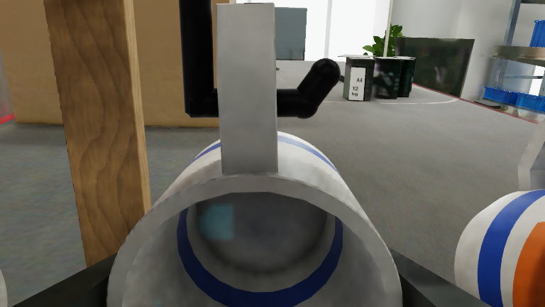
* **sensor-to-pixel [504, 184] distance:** 571 mm
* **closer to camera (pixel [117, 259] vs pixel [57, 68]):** pixel [117, 259]
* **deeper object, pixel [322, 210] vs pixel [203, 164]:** pixel [322, 210]
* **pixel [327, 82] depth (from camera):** 72 mm
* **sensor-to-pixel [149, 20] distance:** 766 mm
